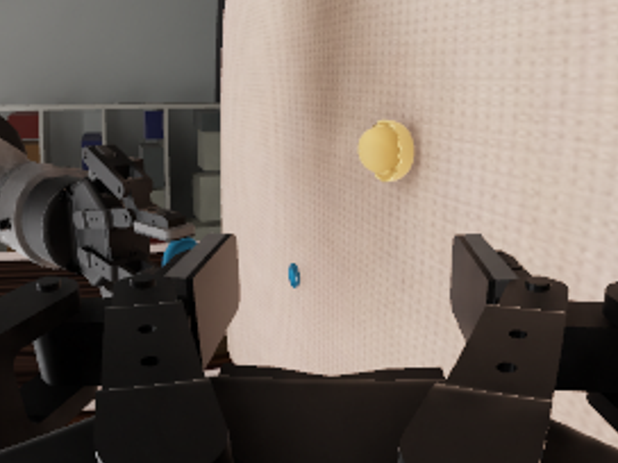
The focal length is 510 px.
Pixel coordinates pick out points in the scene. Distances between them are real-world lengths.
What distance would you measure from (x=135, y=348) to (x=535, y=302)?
0.064 metres

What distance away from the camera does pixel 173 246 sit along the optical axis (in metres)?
0.295

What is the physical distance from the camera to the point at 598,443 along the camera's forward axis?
4.8 cm

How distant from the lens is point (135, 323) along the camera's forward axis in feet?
0.226

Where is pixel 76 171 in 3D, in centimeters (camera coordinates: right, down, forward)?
(-20.4, -4.6, 41.3)

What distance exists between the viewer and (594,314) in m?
0.085

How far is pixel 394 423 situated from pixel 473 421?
0.051 feet

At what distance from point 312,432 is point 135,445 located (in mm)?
22

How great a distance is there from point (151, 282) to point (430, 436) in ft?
0.220

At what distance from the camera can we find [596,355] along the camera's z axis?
82 mm

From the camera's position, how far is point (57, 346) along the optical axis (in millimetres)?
89

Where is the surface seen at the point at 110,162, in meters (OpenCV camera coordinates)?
(-0.135, -0.043, 0.327)

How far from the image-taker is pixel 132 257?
0.350 meters

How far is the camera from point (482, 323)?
0.219ft

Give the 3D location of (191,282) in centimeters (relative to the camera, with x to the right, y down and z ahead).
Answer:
(-2.4, 1.1, 10.3)

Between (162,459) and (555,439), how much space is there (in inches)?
1.59

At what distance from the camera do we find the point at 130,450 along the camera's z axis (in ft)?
0.130
